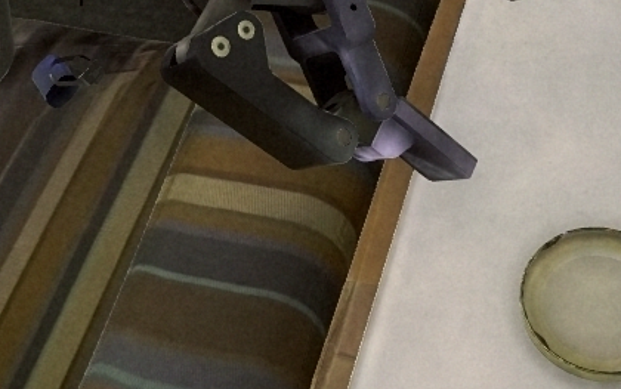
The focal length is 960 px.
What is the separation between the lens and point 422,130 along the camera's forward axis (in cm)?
30.4

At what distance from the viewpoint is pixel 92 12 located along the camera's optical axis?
59.47 inches

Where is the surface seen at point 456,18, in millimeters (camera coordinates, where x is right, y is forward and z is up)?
(84, 543, 102)

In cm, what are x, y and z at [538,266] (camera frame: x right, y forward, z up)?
(10.0, 42.4, -3.1)

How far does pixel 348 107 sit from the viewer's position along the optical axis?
0.961ft

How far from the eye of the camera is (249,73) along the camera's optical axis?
268 mm

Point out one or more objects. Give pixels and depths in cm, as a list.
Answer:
- gold jar lid (596,298): 41.4 cm

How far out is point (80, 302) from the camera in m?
0.734

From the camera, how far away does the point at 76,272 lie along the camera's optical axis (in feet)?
2.453

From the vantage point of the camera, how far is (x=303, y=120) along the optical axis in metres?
0.277

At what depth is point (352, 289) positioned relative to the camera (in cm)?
47.3
